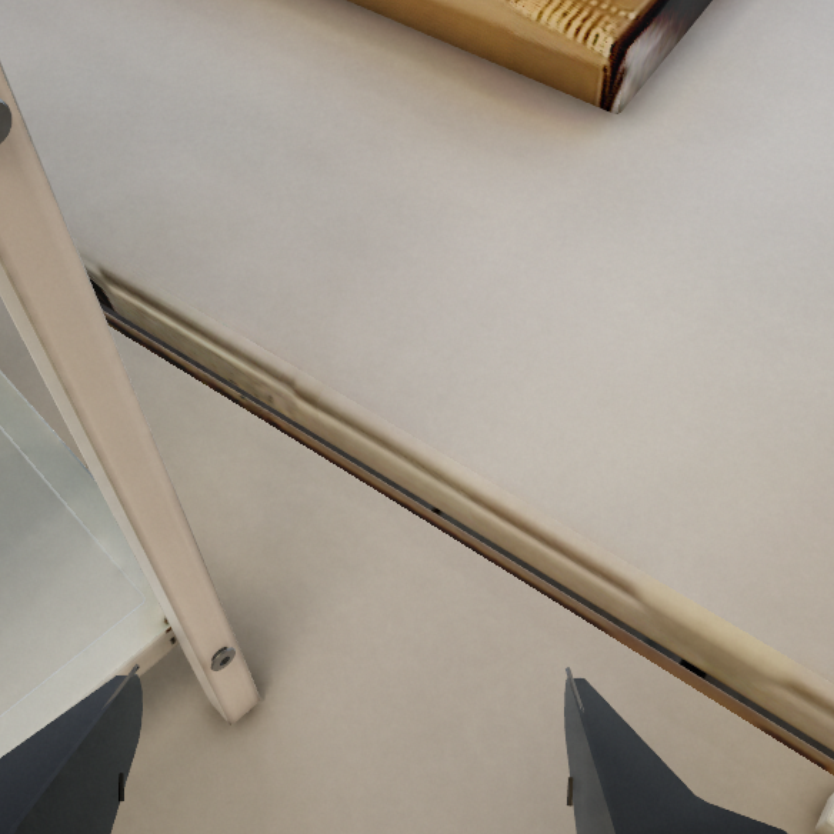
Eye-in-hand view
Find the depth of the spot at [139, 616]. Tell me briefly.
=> The depth is 40.6 centimeters.
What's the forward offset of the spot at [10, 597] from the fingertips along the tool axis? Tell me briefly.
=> 27.3 centimeters.
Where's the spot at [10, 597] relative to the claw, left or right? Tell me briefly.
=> left
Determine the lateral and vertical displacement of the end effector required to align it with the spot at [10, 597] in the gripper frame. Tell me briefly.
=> Move the gripper 14.7 centimeters left and 13.1 centimeters down.
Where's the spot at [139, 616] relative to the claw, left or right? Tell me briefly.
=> From what I can see, left.
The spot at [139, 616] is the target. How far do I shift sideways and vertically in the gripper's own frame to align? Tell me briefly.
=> Shift 9.7 centimeters left and 13.5 centimeters down.
